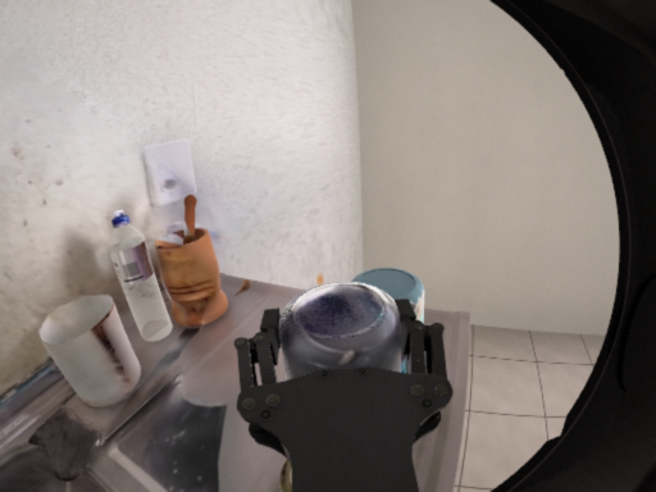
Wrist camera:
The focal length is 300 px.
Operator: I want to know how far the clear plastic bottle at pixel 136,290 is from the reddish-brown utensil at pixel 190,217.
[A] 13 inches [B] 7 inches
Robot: B
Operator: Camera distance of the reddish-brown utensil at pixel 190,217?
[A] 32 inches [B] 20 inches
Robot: B
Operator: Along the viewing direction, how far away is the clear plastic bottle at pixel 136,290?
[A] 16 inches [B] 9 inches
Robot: A
